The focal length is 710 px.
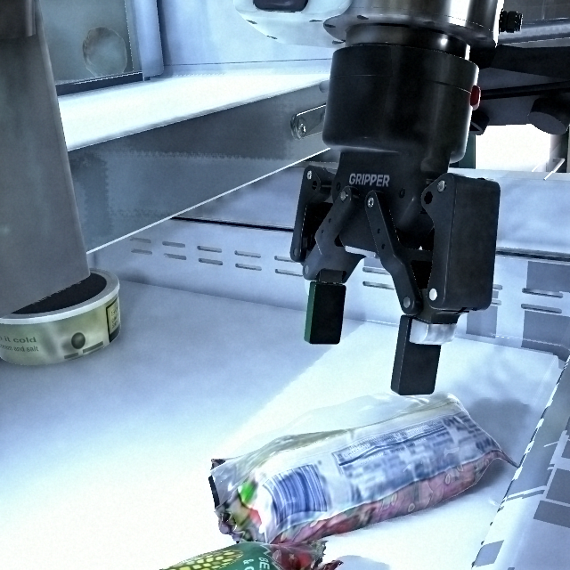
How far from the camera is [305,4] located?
1.118 ft

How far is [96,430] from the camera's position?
1.568ft

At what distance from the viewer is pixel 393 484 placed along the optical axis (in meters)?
0.373

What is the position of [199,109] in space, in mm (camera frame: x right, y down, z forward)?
(-57, -117, 472)

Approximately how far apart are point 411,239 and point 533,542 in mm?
186

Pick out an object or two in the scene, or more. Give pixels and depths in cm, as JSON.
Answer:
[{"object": "crumpled food packet", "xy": [365, 443], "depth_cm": 37.9}]

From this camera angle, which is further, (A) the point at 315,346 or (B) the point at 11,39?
(A) the point at 315,346

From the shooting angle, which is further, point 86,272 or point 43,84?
point 86,272

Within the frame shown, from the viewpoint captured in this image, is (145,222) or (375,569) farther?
(145,222)

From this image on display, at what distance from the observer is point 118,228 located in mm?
419

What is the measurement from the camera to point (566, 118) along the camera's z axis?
0.362m

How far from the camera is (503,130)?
1.514 meters

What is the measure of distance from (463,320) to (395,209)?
0.259 metres

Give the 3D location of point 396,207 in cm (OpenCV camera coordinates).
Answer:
(5.4, -3.7, 34.1)

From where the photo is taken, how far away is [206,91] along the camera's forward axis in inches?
22.56

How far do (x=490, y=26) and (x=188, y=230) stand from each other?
0.418 meters

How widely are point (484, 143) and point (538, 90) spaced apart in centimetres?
107.0

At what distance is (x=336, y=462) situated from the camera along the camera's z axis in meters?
0.369
